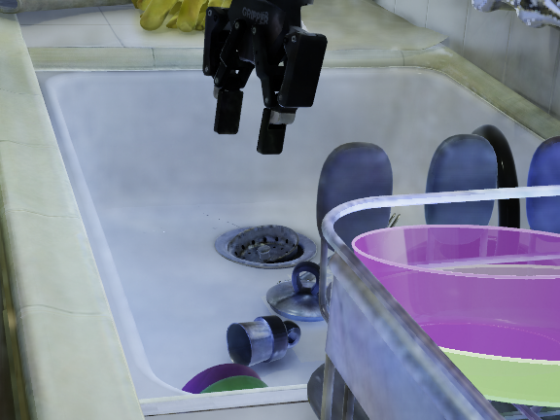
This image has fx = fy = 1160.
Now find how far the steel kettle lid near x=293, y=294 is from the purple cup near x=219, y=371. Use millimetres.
283 millimetres
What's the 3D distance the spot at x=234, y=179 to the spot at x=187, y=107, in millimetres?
105 millimetres
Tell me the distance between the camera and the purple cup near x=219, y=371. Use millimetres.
850 millimetres
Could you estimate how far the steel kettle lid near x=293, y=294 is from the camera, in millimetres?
1124 millimetres
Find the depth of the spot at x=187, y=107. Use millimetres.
1336 millimetres
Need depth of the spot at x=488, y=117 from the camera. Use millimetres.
1263 millimetres
